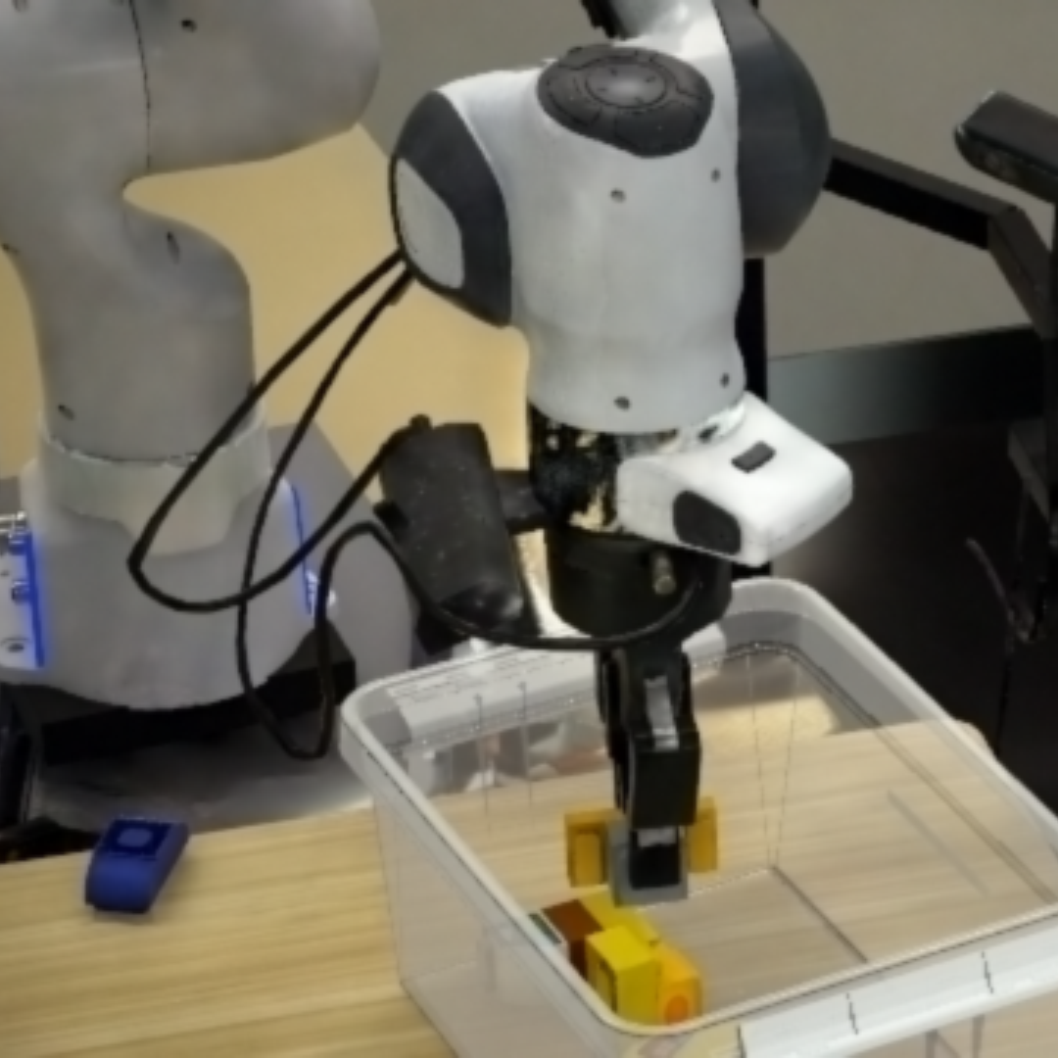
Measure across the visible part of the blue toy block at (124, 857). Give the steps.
True size ≈ 3.7 cm
Endpoints: (99, 843), (165, 881)
Size in pixels = sqrt((165 - 99)^2 + (881 - 843)^2) = 76 px
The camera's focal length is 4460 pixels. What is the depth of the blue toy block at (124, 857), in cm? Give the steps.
Depth = focal length * true size / size in pixels = 4460 * 3.7 / 76 = 217.1 cm
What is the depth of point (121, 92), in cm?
218.0
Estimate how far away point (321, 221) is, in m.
3.02
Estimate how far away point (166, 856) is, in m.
2.12
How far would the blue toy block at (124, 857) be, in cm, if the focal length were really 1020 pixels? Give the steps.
Depth = focal length * true size / size in pixels = 1020 * 3.7 / 76 = 49.7 cm
